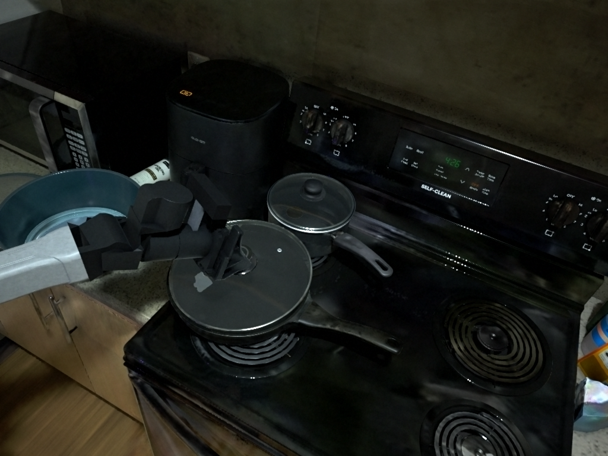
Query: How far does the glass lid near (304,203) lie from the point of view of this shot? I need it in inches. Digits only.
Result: 38.0
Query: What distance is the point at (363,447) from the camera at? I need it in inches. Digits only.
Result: 28.8
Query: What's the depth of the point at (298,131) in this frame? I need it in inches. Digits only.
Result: 41.4
